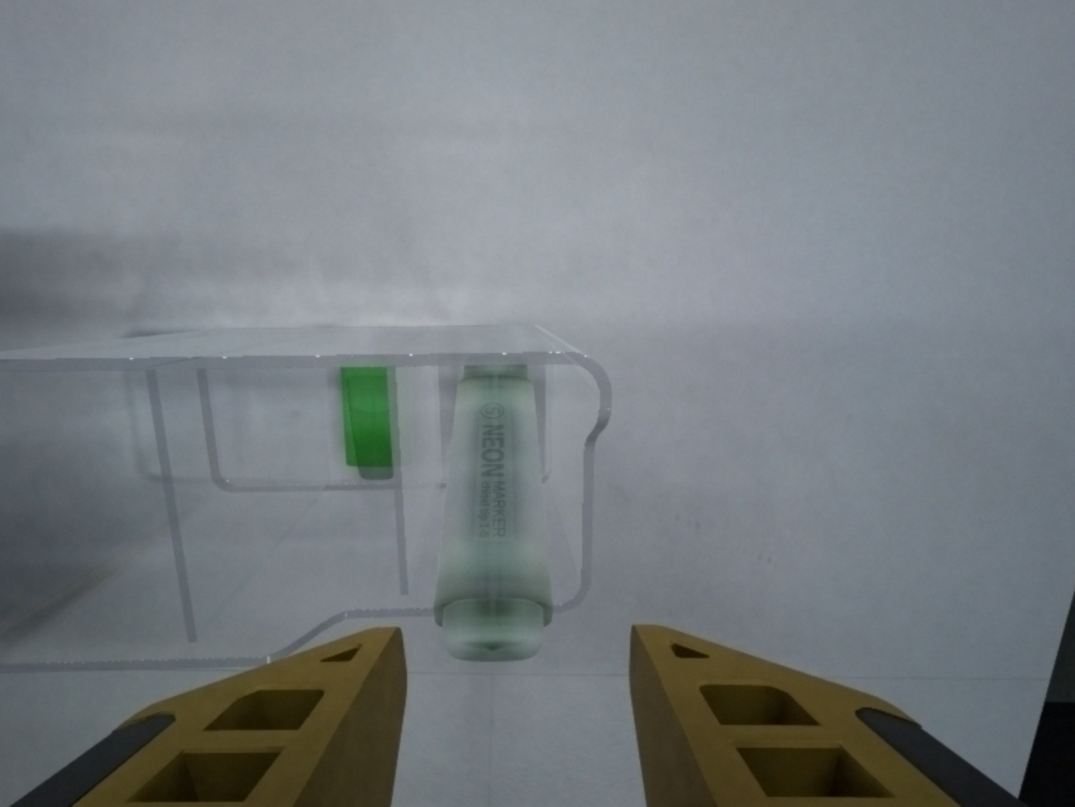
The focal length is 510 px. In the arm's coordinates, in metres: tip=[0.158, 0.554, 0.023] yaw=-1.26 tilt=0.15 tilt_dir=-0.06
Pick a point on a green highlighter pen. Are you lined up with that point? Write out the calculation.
Green highlighter pen: at (489, 463)
Where the gripper would land: (513, 586)
Error right in the image ≈ -0.004 m
Error up in the image ≈ 0.016 m
Image right, in the arm's axes = (cos(yaw), sin(yaw)) = (cos(-1.26), sin(-1.26)) = (0.306, -0.952)
Image up, in the arm's axes = (-sin(yaw), cos(yaw)) = (0.952, 0.306)
Move = error right · image right + error up · image up = -0.004 · (0.306, -0.952) + 0.016 · (0.952, 0.306) = (0.014, 0.009) m
Goal = tip + move = (0.158, 0.554) + (0.014, 0.009) = (0.172, 0.563) m
Distance to move = √(0.014² + 0.009²) = 0.017 m
Lined up (within 0.02 m)? 0.017 < 0.02, so yes
